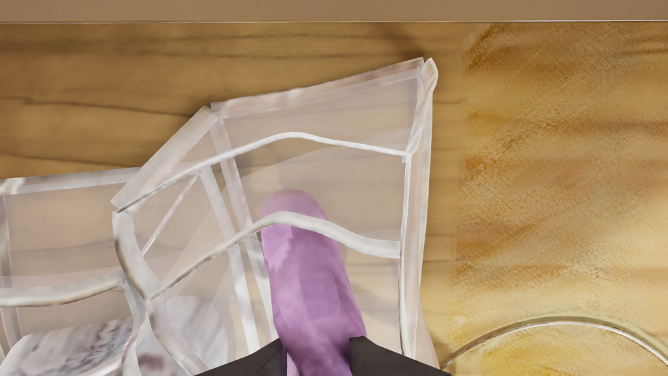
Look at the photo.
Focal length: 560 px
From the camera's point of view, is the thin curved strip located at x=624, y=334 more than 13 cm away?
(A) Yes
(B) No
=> (A)
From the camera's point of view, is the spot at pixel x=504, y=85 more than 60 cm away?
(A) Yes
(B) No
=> (B)
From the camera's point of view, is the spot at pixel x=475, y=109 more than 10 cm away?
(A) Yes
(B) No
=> (A)
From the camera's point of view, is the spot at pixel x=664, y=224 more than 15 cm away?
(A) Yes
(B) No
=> (A)
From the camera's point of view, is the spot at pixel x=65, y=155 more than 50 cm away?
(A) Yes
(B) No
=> (B)
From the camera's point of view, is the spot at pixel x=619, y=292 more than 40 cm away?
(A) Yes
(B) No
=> (B)
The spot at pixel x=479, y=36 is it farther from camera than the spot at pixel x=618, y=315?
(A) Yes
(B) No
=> (B)
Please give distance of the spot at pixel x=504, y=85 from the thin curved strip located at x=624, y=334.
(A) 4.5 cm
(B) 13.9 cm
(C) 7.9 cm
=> (B)
